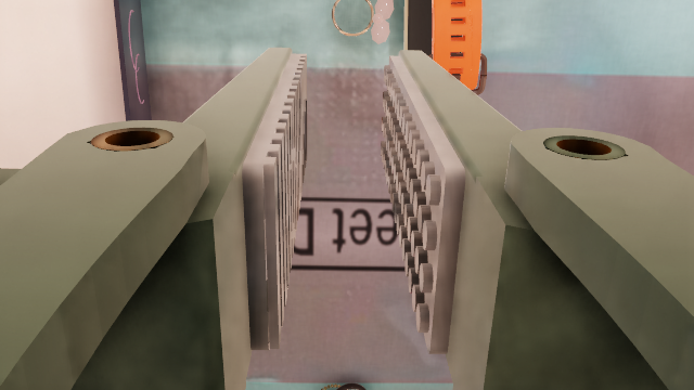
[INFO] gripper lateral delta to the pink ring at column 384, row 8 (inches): 0.7 to the right
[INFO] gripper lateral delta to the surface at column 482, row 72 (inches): 1.9 to the right
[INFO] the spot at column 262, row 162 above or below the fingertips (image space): below
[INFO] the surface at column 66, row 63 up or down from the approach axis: down
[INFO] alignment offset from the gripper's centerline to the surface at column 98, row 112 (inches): 4.4 to the left / 1.5 down
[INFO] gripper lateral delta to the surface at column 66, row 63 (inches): 4.8 to the left
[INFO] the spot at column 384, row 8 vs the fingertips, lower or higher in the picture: higher
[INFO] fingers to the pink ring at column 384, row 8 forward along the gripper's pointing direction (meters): 0.146
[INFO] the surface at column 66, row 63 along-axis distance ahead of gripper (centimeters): 15.1
